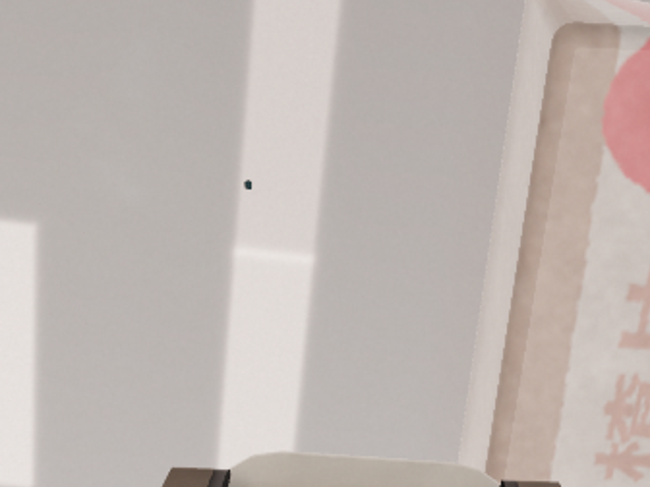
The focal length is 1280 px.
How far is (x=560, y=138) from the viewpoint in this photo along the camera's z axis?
25.9 centimetres

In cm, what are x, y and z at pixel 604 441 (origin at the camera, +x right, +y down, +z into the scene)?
(6.4, 4.5, 28.8)

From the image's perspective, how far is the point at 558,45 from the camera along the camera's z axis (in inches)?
9.93

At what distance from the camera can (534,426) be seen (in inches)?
11.29

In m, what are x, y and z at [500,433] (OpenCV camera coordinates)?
(0.040, 0.043, 0.289)

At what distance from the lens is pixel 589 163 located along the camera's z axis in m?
0.261

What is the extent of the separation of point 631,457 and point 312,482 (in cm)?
16.0

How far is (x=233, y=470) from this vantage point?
0.509 ft

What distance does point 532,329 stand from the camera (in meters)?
0.277

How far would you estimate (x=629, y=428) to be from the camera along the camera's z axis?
287 mm

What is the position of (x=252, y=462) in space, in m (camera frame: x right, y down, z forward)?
(-0.009, 0.026, 0.154)

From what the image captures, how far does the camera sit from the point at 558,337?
10.92 inches

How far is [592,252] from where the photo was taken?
0.269 meters
